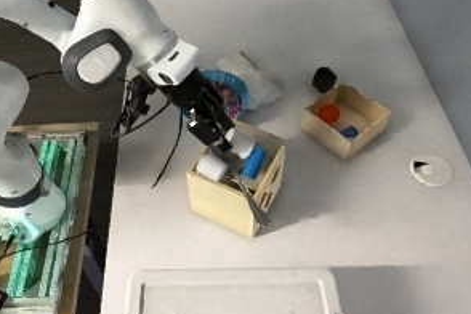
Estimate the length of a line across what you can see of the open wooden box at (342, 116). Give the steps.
Real size: about 14.5 cm
Endpoints: (318, 98), (371, 139)
Apparent size = sqrt((371 - 318)^2 + (139 - 98)^2) = 67 px
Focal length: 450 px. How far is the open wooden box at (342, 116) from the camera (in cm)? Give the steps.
Distance from the camera = focal length * real size / apparent size = 450 * 14.5 / 67 = 97.4 cm
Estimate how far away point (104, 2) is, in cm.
65.7
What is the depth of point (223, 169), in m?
0.81
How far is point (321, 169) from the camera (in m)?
0.98
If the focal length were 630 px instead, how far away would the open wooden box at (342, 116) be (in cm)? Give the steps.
Distance from the camera = focal length * real size / apparent size = 630 * 14.5 / 67 = 136.3 cm
